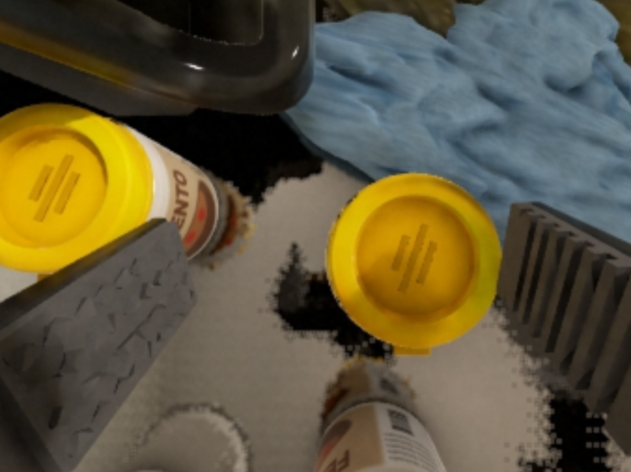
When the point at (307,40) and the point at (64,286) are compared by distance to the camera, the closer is the point at (64,286).
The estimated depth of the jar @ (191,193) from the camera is 12.9 cm.
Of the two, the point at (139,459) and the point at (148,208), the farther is the point at (139,459).
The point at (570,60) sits 11.4 cm from the camera.
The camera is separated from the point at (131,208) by 9.9 cm.
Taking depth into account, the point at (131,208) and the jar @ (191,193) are 3.2 cm apart.
